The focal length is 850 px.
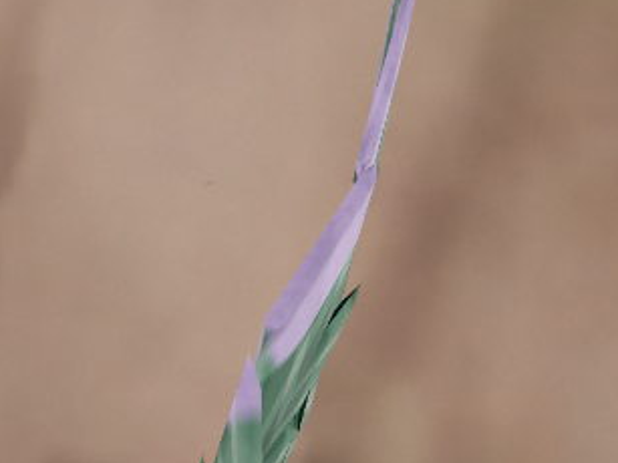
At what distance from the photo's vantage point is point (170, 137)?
81.7 centimetres

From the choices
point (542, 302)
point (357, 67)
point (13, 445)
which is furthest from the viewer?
point (357, 67)

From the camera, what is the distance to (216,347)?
0.77 metres

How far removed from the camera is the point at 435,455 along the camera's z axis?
75.2 centimetres

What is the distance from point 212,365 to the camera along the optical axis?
76.4 centimetres

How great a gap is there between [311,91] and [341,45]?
58 mm

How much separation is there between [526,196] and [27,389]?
0.50 m

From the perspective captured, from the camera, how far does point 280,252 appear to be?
2.604 ft

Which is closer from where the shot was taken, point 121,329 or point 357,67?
point 121,329

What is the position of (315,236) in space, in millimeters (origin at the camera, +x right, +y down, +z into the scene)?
(5, 5, 799)

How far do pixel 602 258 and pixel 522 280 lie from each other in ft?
0.26

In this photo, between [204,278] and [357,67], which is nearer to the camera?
[204,278]

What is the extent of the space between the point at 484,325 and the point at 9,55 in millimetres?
527

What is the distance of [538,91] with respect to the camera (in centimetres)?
84.6

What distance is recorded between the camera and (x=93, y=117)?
81.9 centimetres

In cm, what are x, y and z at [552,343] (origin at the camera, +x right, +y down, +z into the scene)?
(22.5, 10.3, 78.3)

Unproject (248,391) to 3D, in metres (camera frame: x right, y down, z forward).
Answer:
(-0.010, 0.027, 0.140)

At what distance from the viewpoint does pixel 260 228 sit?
0.80 meters

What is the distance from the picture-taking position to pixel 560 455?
0.76m

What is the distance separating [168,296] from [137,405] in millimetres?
102

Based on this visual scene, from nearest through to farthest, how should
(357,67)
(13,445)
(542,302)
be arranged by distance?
(13,445), (542,302), (357,67)

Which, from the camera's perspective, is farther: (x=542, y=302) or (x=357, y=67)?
(x=357, y=67)

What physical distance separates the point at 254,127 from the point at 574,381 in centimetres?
38.2
